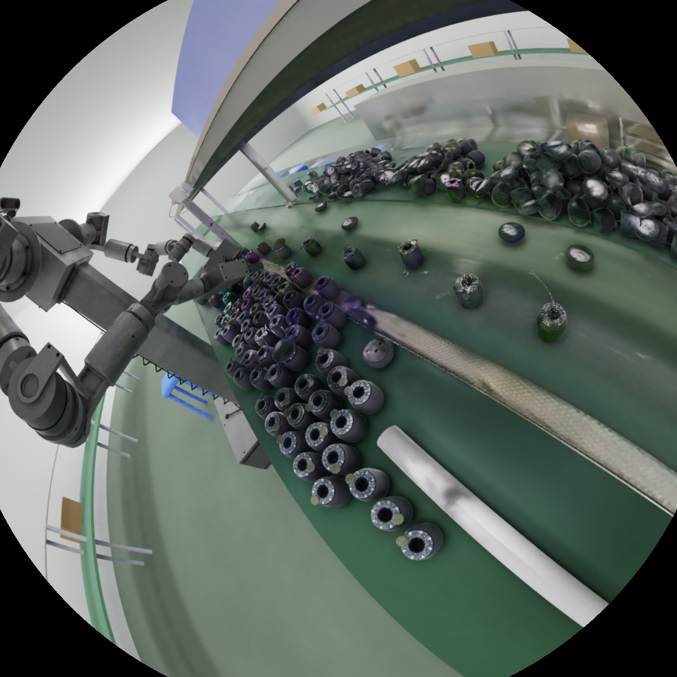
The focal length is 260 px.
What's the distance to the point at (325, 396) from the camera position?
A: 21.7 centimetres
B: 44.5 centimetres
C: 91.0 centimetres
B

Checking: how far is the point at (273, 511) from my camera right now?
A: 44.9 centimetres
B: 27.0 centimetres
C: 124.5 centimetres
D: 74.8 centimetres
C

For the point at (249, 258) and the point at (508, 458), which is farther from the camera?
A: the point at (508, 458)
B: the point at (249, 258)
B

